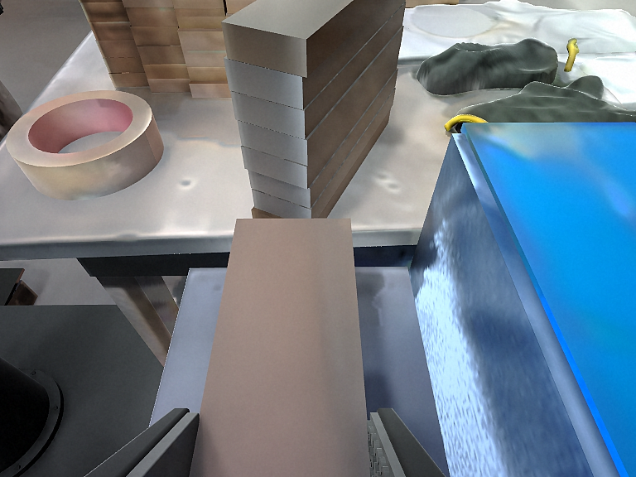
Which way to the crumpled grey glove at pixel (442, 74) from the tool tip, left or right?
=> right
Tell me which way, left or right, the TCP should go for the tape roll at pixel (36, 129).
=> left
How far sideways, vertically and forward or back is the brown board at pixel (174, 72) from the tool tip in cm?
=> 13.8 left, then 25.5 up, then 26.7 forward
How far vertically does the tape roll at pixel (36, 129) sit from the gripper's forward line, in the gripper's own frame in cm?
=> 16.6 up
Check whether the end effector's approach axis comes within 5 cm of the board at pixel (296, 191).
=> no
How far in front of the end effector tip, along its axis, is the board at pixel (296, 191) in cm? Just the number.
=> 13.0
